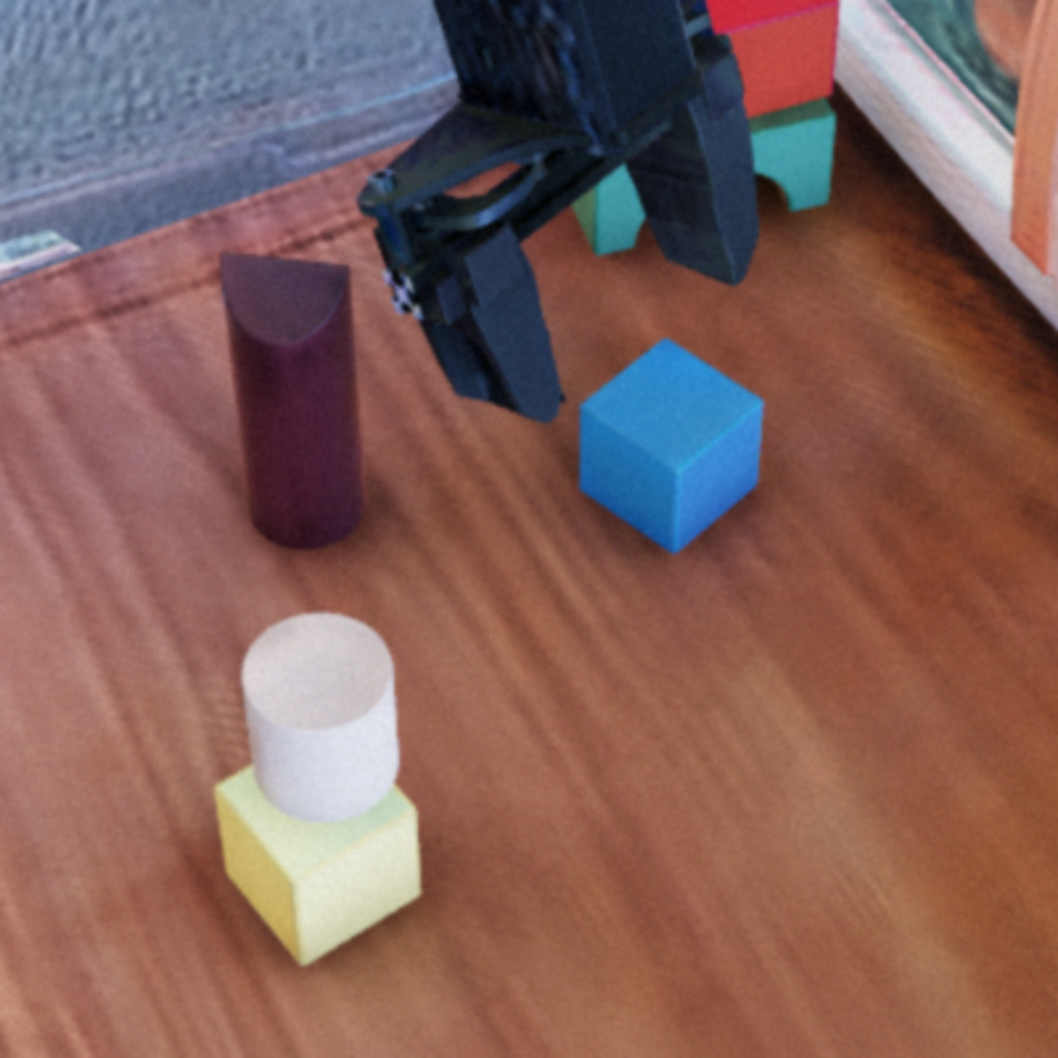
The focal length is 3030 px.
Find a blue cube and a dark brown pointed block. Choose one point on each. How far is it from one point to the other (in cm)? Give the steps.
Blue cube: pixel (654, 421), depth ≈ 66.3 cm
Dark brown pointed block: pixel (316, 482), depth ≈ 66.3 cm
Difference across the image ≈ 7.5 cm
Depth difference = 66.3 − 66.3 = 0.0 cm
Straight-line distance = √(difference across the image² + depth difference²) = √(7.5² + 0.0²) = 7.5 cm
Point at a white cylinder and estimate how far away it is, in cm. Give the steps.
Position in the image: (292, 691)
Edge pixels: (313, 614), (327, 822)
Span in the image = √((327 − 313)² + (822 − 614)²) = 208 px
True span ≈ 4.1 cm
Distance = focal length × true span ÷ span in the image = 3030 × 4.1 ÷ 208 = 59.7 cm
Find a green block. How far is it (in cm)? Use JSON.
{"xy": [808, 146], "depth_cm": 73.1}
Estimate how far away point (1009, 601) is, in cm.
66.2
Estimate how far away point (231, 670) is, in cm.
65.9
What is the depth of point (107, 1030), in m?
0.599
